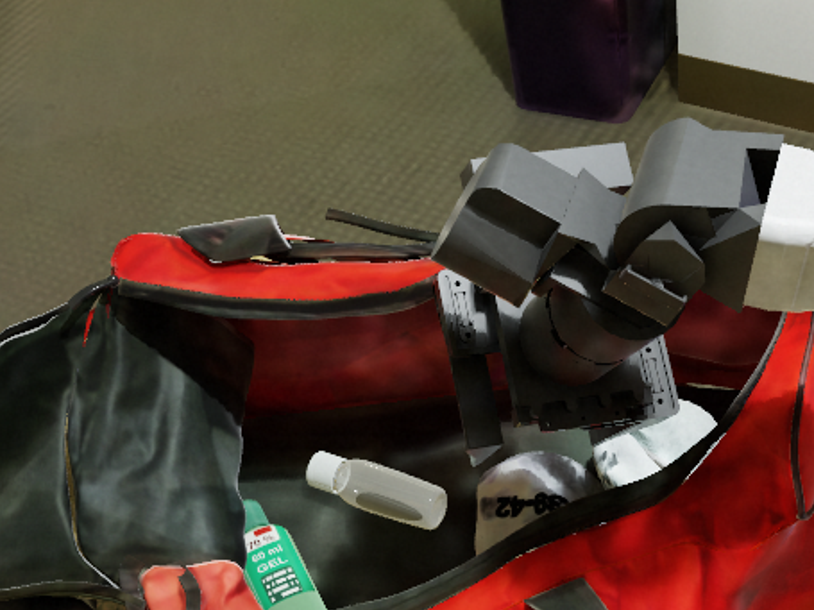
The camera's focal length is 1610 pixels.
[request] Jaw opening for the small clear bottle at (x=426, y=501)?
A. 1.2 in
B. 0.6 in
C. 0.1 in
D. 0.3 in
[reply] A.
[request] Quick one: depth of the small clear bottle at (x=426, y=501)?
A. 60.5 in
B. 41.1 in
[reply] B.
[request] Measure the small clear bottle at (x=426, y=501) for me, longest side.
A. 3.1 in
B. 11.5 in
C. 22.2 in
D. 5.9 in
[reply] A.
